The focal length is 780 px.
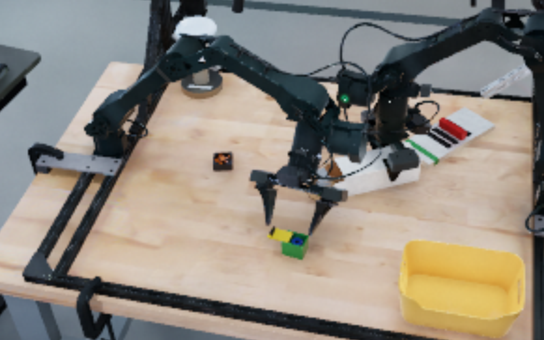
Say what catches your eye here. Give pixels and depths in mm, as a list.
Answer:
- bin (475, 294): 1407 mm

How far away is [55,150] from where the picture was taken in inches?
65.92

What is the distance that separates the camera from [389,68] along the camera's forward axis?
1438 millimetres

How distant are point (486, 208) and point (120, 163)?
2.489 ft

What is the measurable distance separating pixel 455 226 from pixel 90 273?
0.707 m

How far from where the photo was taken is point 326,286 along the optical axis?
4.695 ft

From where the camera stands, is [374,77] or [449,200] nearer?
[374,77]

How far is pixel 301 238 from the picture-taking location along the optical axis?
148.7cm

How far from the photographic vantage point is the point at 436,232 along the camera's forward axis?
1.527 metres

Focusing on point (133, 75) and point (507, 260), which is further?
point (133, 75)

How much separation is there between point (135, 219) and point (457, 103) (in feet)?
2.568

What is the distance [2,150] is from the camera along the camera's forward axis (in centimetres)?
307.1

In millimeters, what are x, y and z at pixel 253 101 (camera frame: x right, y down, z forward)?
(-46, -161, 1861)

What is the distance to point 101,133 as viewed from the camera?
1.624m

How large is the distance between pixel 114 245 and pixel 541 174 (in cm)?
80.9

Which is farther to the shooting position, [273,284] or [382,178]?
[382,178]

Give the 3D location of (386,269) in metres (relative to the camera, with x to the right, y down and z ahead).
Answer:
(0.209, 0.185, 1.459)

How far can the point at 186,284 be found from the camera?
4.727 feet
